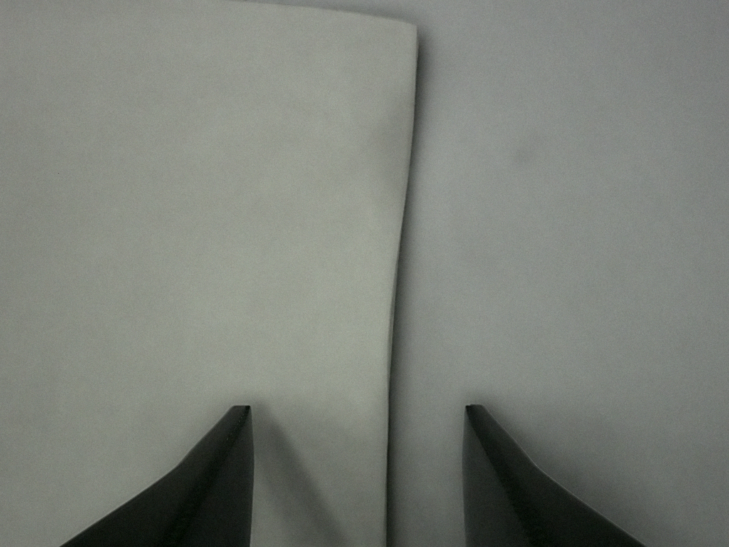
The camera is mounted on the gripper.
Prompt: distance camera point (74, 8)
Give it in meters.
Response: About 0.125 m from the camera.

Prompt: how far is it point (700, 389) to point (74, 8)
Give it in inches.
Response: My estimate is 5.3 in.

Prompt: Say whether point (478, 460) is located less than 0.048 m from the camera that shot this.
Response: No

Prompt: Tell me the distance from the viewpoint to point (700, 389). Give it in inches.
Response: 5.5 in from the camera.

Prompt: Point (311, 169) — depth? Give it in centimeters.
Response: Point (311, 169) sits about 12.8 cm away.

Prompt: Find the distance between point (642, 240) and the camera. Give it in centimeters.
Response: 13.5 cm.

